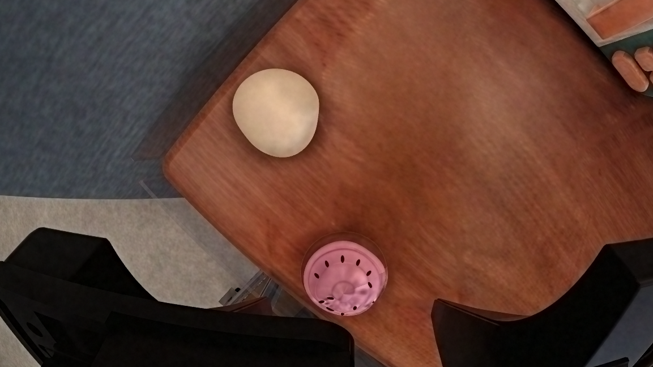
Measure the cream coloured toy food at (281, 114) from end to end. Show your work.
Actual size ~ 5.1 cm
Edges: (246, 79), (309, 142)
Size in pixels = sqrt((309 - 246)**2 + (142 - 79)**2) = 89 px
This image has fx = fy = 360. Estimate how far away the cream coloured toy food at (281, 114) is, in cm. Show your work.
Depth = focal length * actual size / size in pixels = 360 * 5.1 / 89 = 20.6 cm
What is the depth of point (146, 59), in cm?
19.3
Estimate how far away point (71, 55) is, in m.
0.144
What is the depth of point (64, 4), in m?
0.123
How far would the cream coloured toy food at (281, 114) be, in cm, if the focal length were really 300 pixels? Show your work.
Depth = focal length * actual size / size in pixels = 300 * 5.1 / 89 = 17.2 cm
